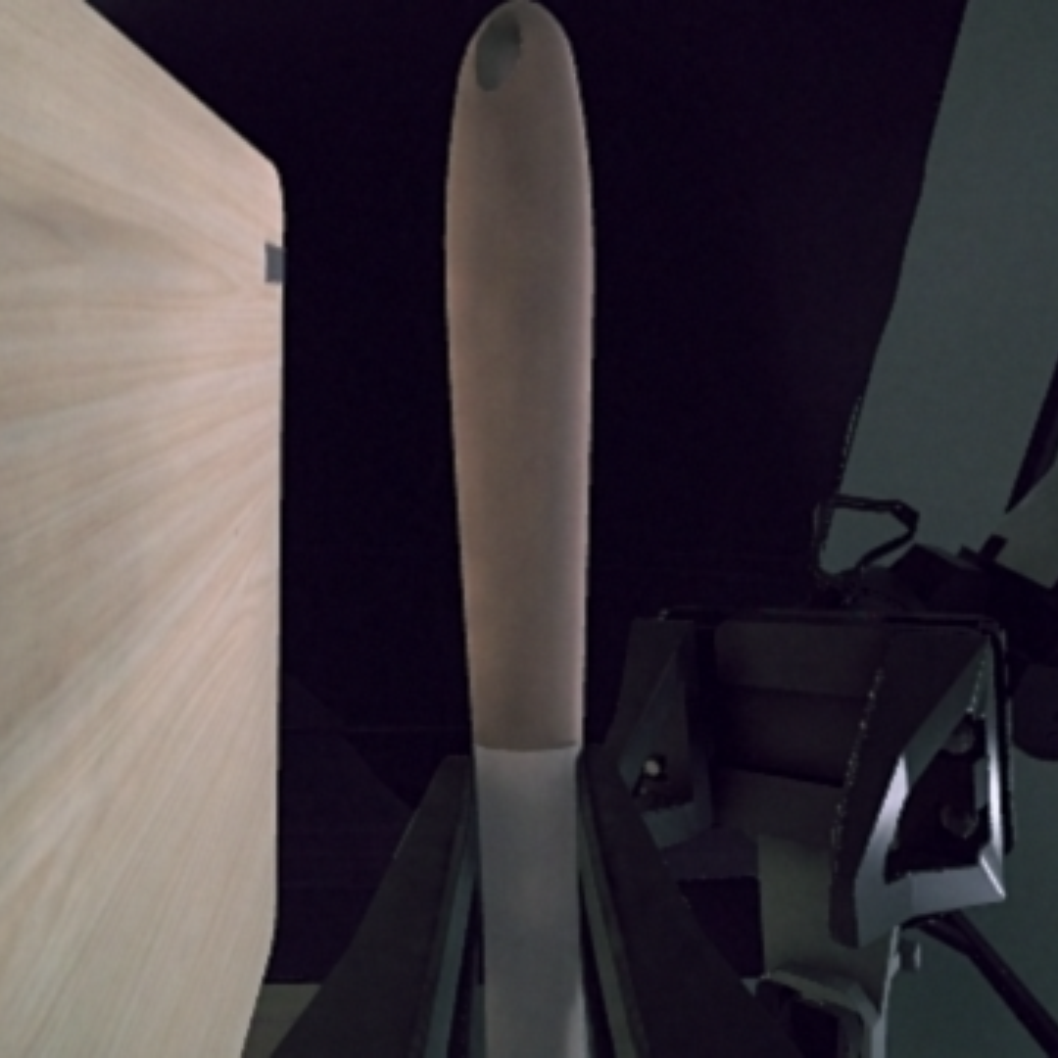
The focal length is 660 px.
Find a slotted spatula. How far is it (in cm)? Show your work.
Pixel: (509, 104)
Edges: (462, 529), (587, 529)
Size in pixels = 587 - 462 = 125 px
Real size ~ 1.8 cm
Distance = focal length * real size / size in pixels = 660 * 1.8 / 125 = 9.5 cm
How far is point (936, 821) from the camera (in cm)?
16.7
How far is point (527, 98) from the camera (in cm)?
9.8
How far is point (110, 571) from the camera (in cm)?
22.5
